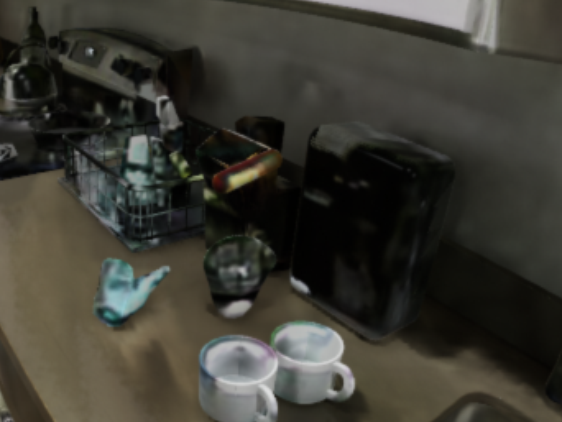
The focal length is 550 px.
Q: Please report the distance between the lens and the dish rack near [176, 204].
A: 108.2 centimeters
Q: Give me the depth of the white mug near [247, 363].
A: 64.7 centimeters
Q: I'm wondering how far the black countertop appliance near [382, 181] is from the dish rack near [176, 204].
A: 52.1 centimeters
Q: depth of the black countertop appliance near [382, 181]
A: 68.2 centimeters
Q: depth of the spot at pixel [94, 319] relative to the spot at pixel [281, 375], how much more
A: 11.6 centimeters
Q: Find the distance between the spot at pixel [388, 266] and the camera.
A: 70.4 centimeters
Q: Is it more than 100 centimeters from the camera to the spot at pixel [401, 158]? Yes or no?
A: no
